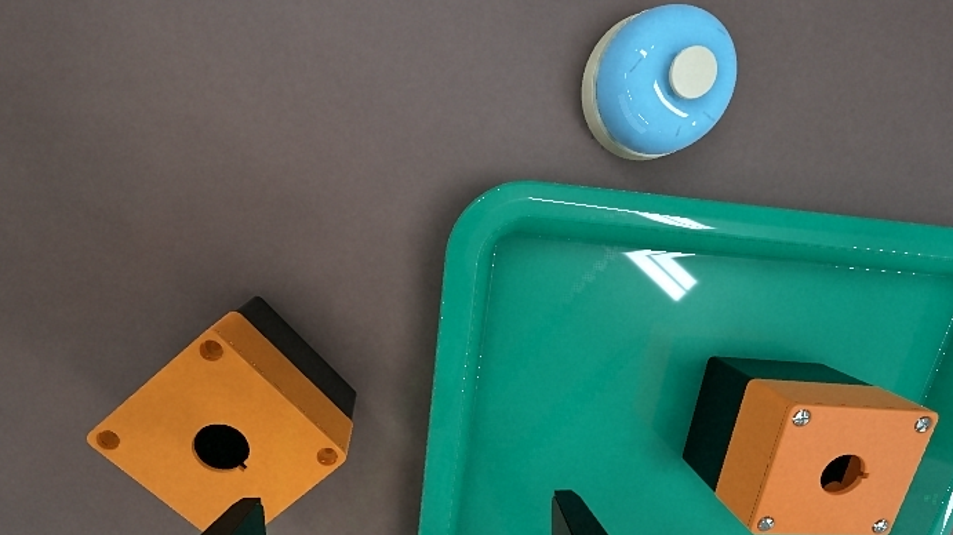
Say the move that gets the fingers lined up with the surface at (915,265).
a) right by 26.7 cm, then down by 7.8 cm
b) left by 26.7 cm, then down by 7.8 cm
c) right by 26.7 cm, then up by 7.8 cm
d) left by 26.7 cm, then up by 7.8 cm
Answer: c) right by 26.7 cm, then up by 7.8 cm
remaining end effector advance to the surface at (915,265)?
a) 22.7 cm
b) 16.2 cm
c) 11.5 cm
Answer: c) 11.5 cm
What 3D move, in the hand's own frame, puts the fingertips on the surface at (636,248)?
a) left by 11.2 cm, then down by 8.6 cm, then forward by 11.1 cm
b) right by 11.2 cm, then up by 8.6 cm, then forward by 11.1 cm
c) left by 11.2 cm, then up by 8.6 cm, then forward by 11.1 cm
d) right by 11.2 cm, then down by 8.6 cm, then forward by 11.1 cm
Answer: b) right by 11.2 cm, then up by 8.6 cm, then forward by 11.1 cm
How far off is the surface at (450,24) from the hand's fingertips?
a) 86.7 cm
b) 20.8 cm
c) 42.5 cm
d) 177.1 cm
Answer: b) 20.8 cm
